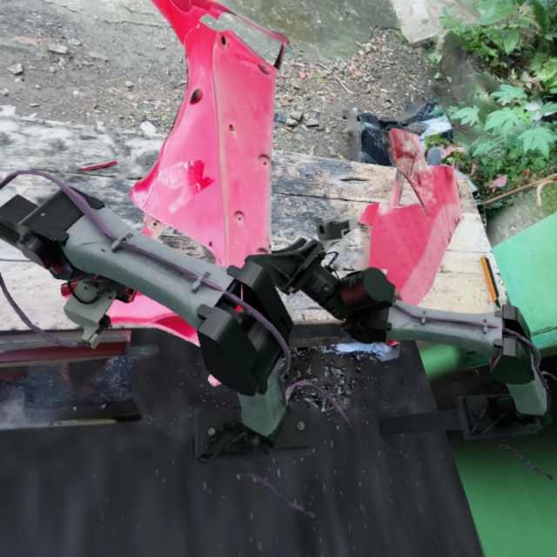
distance camera the large red fairing panel at pixel (227, 209)
Roughly is fine.
around 67 centimeters
distance camera the long thin brown rod at pixel (494, 200)
Roughly is fine.
around 177 centimeters
distance camera pixel (152, 256)
Roughly is fine.
around 40 centimeters
distance camera pixel (108, 286)
Roughly is fine.
around 60 centimeters
distance camera the red plastic fairing at pixel (410, 248)
Roughly is fine.
around 100 centimeters
